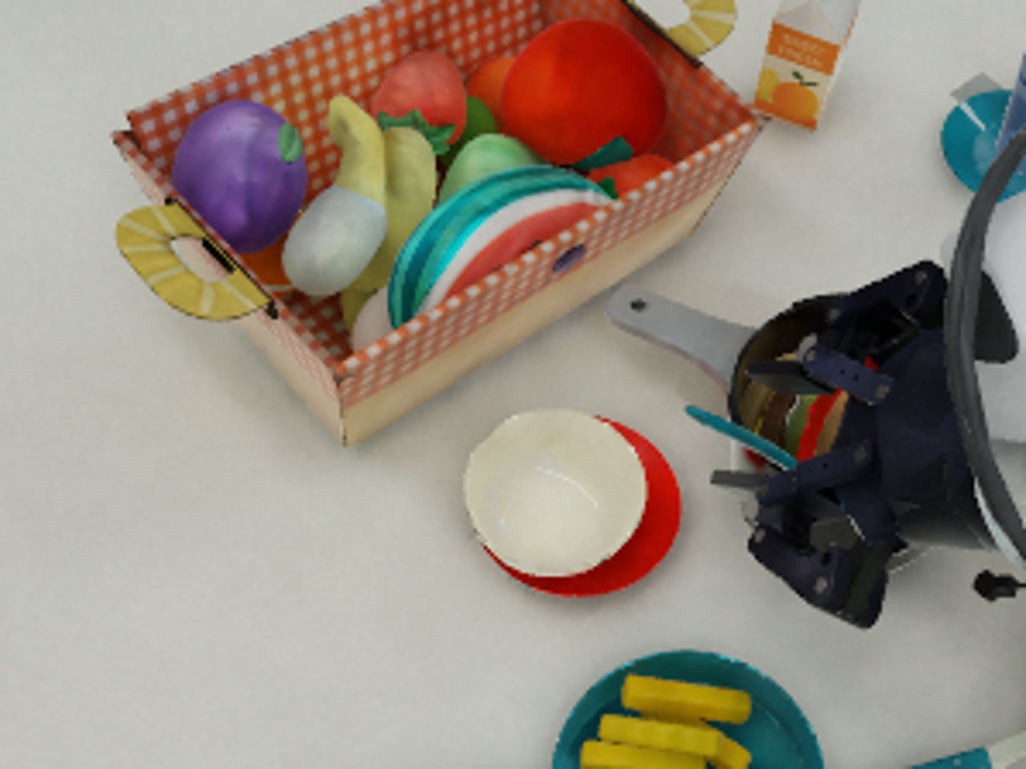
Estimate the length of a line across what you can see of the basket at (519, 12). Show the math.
Physical size ≈ 18.8 cm
Edges: (373, 4), (521, 340)
Size in pixels = √((521 - 373)² + (340 - 4)²) = 367 px
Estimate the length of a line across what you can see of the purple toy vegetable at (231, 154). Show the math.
Physical size ≈ 6.7 cm
Edges: (196, 116), (294, 221)
Size in pixels = √((294 - 196)² + (221 - 116)²) = 144 px
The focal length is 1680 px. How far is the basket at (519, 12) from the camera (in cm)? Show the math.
Depth = focal length × physical size / size in pixels = 1680 × 18.8 / 367 = 86.1 cm
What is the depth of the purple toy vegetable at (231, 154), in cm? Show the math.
Depth = focal length × physical size / size in pixels = 1680 × 6.7 / 144 = 78.2 cm
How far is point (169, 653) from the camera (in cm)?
72.0
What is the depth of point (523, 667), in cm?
74.0
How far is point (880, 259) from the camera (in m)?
0.92
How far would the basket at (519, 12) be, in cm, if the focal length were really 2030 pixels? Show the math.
Depth = focal length × physical size / size in pixels = 2030 × 18.8 / 367 = 104.0 cm
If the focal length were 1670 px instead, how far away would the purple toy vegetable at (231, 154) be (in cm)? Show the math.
Depth = focal length × physical size / size in pixels = 1670 × 6.7 / 144 = 77.7 cm
